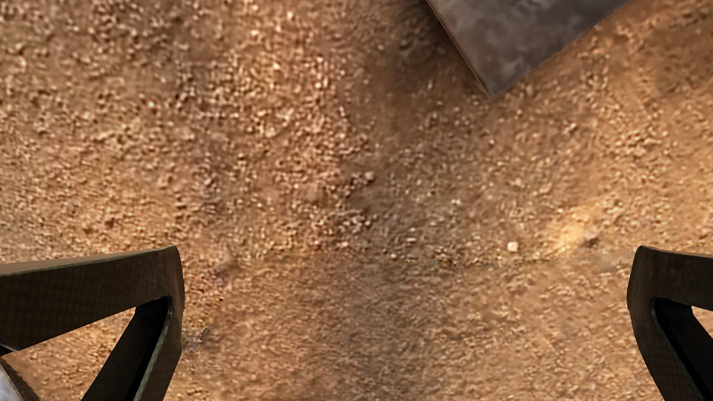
- What is the depth value of the spot at (620,34)?
- 0.248 m
- Could you figure out which of the spot at (555,381) and the spot at (174,269) is farther away?
- The spot at (555,381)
- Camera distance of the spot at (123,326)?
- 0.315 m
- Measure the spot at (617,147) to the spot at (174,269), straight line.
- 0.254 m
- How far back from the lens is the spot at (439,156)?
- 0.273 m
- How far is the spot at (617,147) from me, looking through this camera?
- 0.268 m
